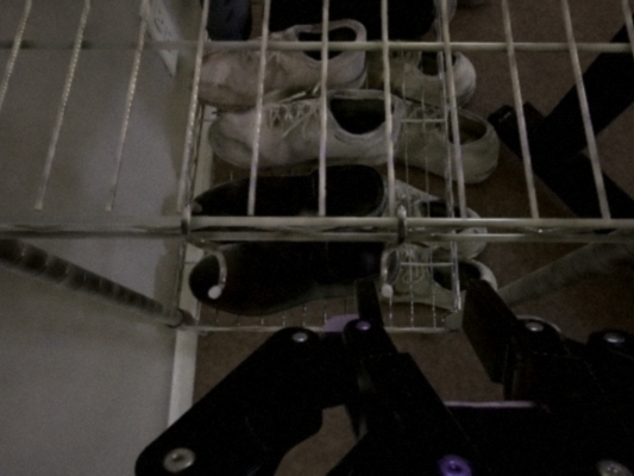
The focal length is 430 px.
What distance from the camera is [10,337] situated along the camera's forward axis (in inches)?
12.97

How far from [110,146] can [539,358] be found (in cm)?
49.0

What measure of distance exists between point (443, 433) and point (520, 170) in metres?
0.844

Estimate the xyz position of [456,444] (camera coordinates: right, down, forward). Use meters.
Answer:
(0.024, 0.036, 0.073)

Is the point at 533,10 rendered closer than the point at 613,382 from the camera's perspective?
No

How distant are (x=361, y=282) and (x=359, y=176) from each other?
1.525 ft

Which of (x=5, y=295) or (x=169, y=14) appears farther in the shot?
(x=169, y=14)

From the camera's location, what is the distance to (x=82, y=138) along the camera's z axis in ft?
1.404

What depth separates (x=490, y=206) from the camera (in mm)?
797

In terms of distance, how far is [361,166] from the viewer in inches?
22.74

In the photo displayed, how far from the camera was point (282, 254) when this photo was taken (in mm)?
544

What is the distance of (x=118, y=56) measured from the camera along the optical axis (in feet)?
1.643

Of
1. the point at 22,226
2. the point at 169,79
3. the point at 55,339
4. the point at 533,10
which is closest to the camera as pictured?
the point at 22,226

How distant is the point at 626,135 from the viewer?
0.833 m

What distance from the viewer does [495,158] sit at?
30.01 inches

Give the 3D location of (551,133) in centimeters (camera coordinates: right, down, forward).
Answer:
(38.7, -17.2, 69.8)

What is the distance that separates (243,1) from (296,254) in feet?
1.431
